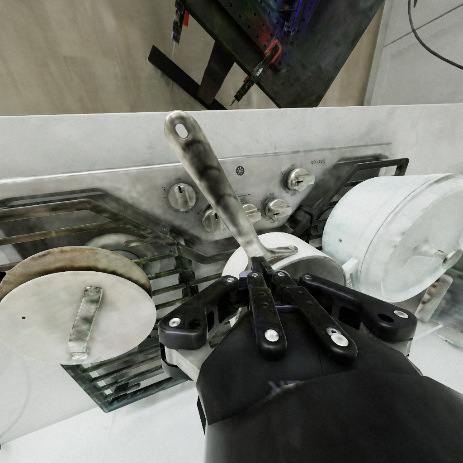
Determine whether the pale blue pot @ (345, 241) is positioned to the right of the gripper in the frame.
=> yes
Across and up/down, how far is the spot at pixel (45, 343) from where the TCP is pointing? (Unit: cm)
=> left: 31.0 centimeters, down: 15.4 centimeters
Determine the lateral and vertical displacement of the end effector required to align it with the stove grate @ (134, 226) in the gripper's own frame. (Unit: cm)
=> left: 16.5 centimeters, up: 2.2 centimeters
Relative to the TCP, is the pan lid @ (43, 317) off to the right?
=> no
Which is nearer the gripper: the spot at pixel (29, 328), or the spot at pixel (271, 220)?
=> the spot at pixel (271, 220)
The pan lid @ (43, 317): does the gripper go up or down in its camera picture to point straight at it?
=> down
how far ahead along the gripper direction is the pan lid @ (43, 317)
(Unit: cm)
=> approximately 5.3 centimeters
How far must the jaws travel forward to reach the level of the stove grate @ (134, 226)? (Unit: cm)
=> approximately 8.8 centimeters
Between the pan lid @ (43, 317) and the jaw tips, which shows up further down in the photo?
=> the pan lid @ (43, 317)
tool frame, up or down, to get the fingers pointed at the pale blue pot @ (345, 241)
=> down
